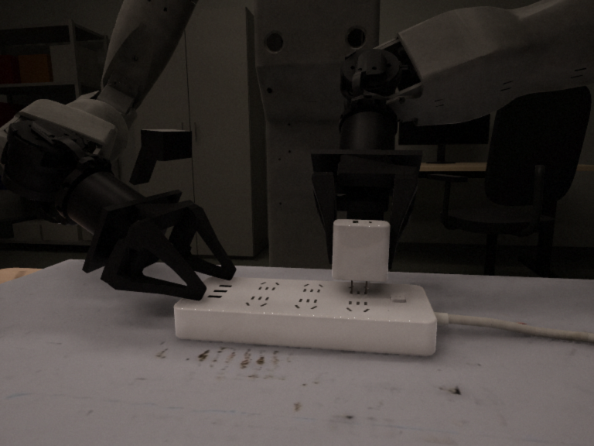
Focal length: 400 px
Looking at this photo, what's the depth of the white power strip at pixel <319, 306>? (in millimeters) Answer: 324 millimetres
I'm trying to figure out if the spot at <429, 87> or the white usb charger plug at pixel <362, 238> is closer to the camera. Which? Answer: the white usb charger plug at pixel <362, 238>
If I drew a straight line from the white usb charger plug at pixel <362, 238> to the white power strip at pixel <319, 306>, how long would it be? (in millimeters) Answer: 66 millimetres
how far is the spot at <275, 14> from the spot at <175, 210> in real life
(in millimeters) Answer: 368 millimetres
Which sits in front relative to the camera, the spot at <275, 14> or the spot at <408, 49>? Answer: the spot at <408, 49>
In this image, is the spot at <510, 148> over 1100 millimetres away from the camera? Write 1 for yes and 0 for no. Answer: 1
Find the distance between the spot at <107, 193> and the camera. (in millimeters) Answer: 361 millimetres
